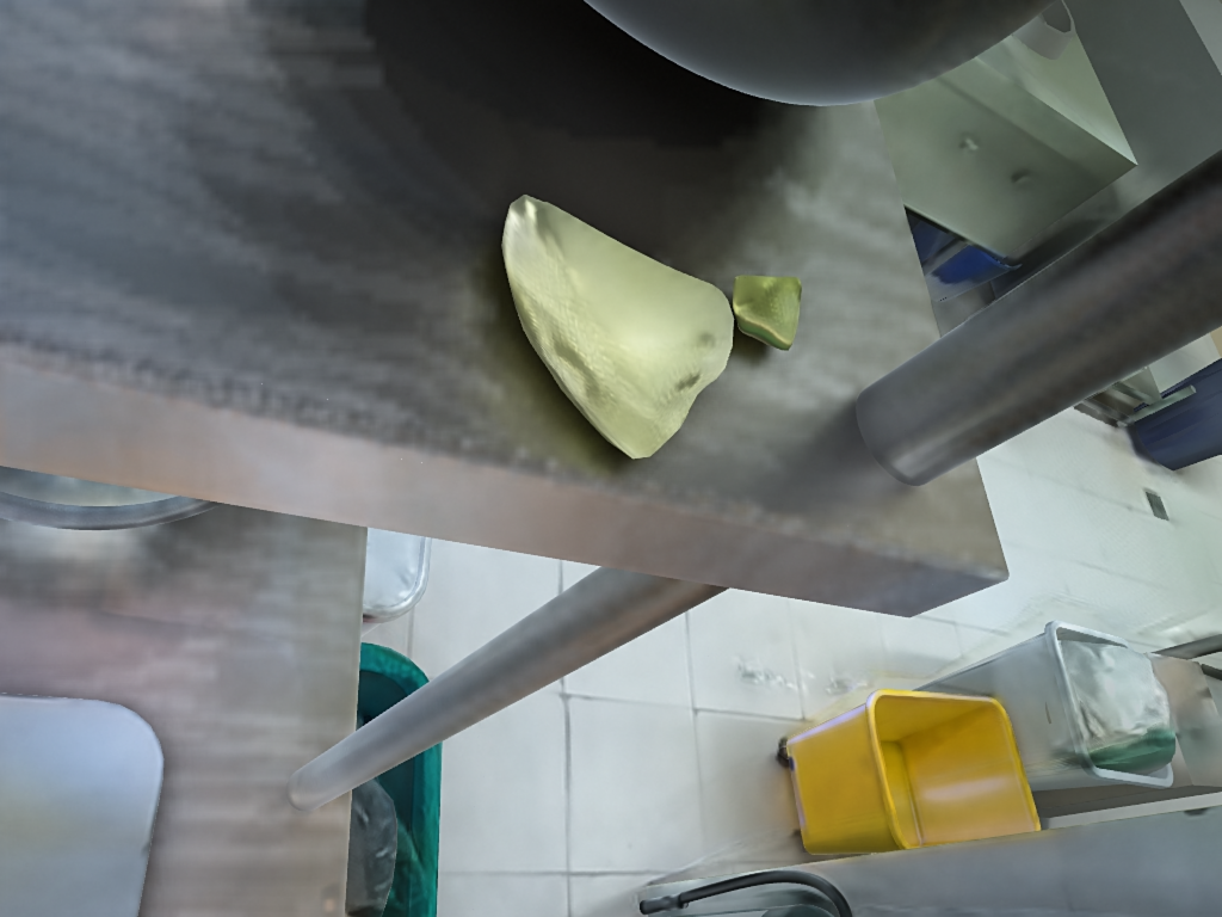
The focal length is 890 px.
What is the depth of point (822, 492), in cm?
17.8
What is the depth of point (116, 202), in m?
0.120
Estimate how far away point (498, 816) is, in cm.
146.5
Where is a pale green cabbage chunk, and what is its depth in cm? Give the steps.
Location: (637, 388)
Endpoints: (510, 290), (705, 387)
Span in the image = √((705 − 510)² + (387 − 290)²) = 218 px
Physical span ≈ 3.7 cm
Distance from the camera = focal length × physical span / span in the image = 890 × 3.7 / 218 = 15.1 cm
